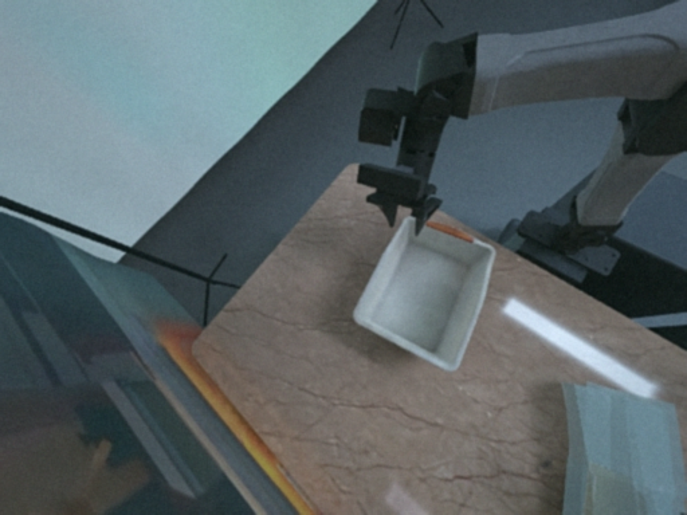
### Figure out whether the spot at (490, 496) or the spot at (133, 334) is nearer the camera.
Out of the spot at (133, 334) and the spot at (490, 496), closest to the camera is the spot at (490, 496).

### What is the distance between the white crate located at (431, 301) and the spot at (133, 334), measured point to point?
distance from the white crate located at (431, 301) to the spot at (133, 334) is roughly 668 mm

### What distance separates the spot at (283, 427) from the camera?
The range from the camera to the spot at (283, 427) is 561 mm.

